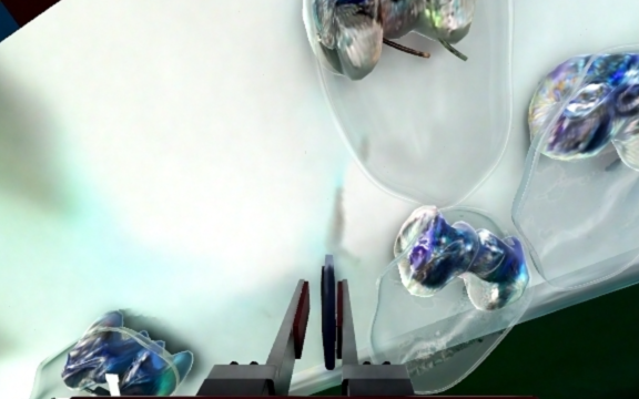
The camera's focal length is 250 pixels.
- How far into the scene is pixel x=192, y=19, counting from the camera?
- 18 cm.
- What's farther from the viewpoint: the clear plastic package @ x=466, y=300 or pixel x=225, y=308?
- Pixel x=225, y=308.
- So how far away from us is the dark narrow strip @ x=328, y=330 in this picture?
- 22 cm.
- In terms of distance from the camera, by what margin does pixel x=185, y=39 exceed pixel x=352, y=330?
- 6 cm.
- Pixel x=236, y=13 — depth?
- 17 cm.
- Report the depth value at pixel x=334, y=160.
- 19 cm.
